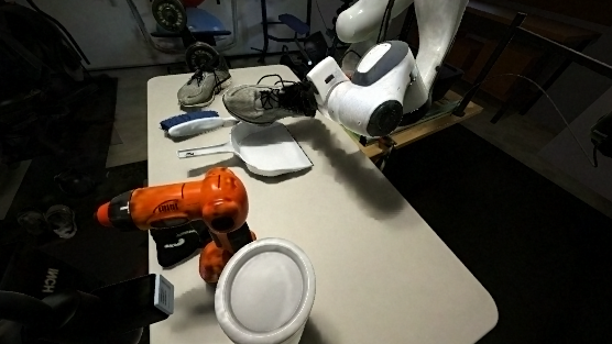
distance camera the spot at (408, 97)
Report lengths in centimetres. Maybe 42.1cm.
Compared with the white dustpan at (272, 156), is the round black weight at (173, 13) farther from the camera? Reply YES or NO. YES
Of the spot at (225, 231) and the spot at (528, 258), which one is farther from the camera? The spot at (528, 258) is further away.
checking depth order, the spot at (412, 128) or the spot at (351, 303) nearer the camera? The spot at (351, 303) is closer to the camera.
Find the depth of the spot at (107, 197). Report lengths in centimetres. The camera is 155.1cm from the spot at (107, 197).
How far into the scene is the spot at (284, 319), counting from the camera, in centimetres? 22.6cm, roughly.
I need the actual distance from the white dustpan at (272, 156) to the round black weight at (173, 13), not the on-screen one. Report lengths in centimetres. Straight line: 86.5cm.
